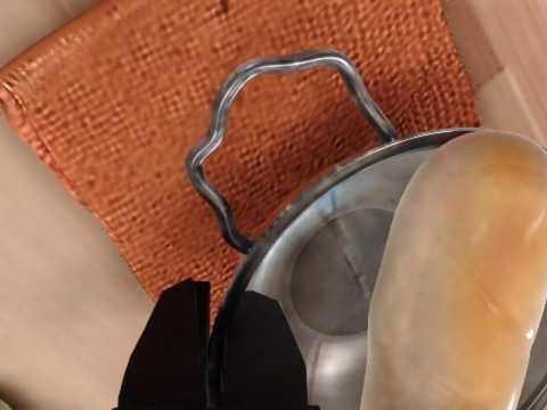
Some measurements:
Input: The spot at pixel (x=121, y=75) vs the bun at (x=491, y=211), which is nearer the lens?
Output: the bun at (x=491, y=211)
Input: What's the z-distance of the spot at pixel (x=507, y=363) from the camera? Round it.
Output: 14 cm
Input: The spot at pixel (x=507, y=363) to the spot at pixel (x=445, y=211), how far? Round it.
Output: 3 cm
Input: ok so the spot at pixel (x=121, y=10) and the spot at pixel (x=445, y=211), which one is further away from the camera in this shot
Output: the spot at pixel (x=121, y=10)
Input: I need to know if the spot at pixel (x=32, y=91) is closer than 30 cm to the camera. (Y/N)
Output: Y
